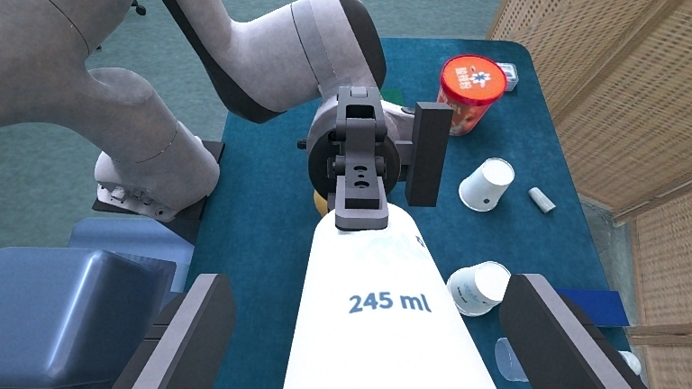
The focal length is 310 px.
**Question:** Compute the real length of the white paper cup at <497, 171>. Report lengths in m.
**Answer:** 0.104 metres

**Question:** How broad is the white paper cup at <497, 171>? Report lengths in m.
**Answer:** 0.063 metres

**Question:** What is the distance between the camera and the white paper cup at <497, 171>? Report lengths in m.
**Answer:** 0.523 metres

